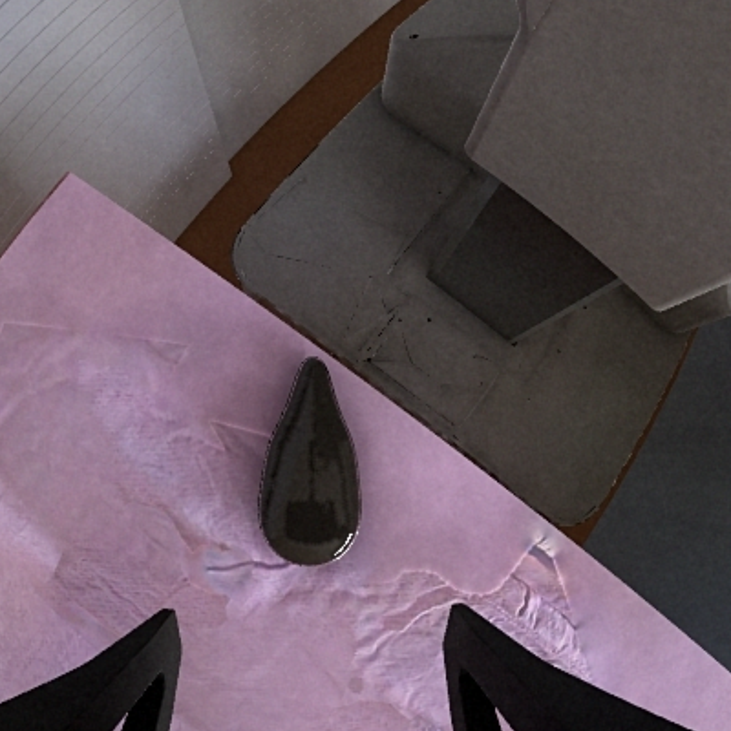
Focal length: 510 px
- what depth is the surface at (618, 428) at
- 535 millimeters
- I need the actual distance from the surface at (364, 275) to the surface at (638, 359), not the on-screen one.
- 335 millimeters
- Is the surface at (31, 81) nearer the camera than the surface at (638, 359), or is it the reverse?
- The surface at (31, 81)
